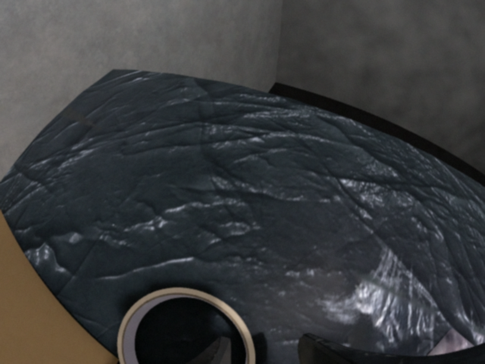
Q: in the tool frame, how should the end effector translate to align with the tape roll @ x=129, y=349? Left: 0.09 metres and down: 0.05 metres.
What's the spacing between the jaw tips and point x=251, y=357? 0.04 metres.
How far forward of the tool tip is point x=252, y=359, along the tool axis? 0.01 metres.
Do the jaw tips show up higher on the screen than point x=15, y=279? No.
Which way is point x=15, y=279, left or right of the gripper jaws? Left.
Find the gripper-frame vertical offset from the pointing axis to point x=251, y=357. Down: 0.04 metres.
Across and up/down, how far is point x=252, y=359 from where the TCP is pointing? Left: 0.00 metres and down: 0.04 metres.
